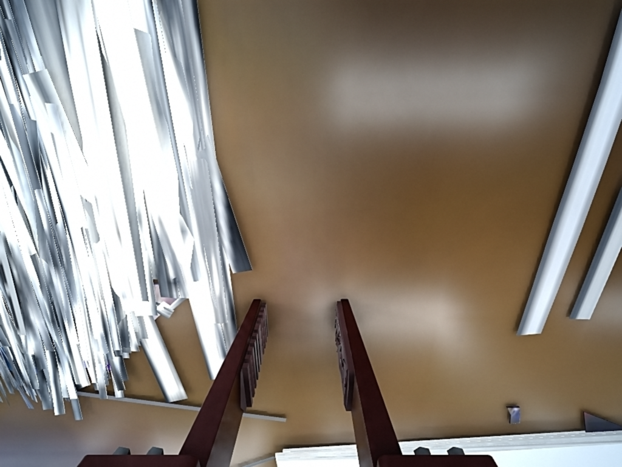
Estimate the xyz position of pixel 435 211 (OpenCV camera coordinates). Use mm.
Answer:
(58, -10, 114)

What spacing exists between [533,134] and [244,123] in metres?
0.120

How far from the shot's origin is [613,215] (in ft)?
0.370

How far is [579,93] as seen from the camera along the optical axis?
9.9cm

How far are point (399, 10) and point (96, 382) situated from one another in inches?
9.01

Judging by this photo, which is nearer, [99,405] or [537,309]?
[537,309]

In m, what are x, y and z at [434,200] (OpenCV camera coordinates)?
(0.056, -0.015, 0.112)

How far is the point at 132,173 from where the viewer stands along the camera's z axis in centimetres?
10.5

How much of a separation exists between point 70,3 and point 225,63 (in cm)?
5.1

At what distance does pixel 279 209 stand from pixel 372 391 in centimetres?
7.8

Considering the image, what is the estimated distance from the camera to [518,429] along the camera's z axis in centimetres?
16.2

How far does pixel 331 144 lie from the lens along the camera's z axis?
10.4 cm

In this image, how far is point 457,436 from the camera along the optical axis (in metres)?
0.164

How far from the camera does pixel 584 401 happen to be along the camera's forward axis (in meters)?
0.154

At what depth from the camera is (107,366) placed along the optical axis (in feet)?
0.461

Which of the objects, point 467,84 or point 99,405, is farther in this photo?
point 99,405

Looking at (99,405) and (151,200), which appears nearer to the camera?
(151,200)
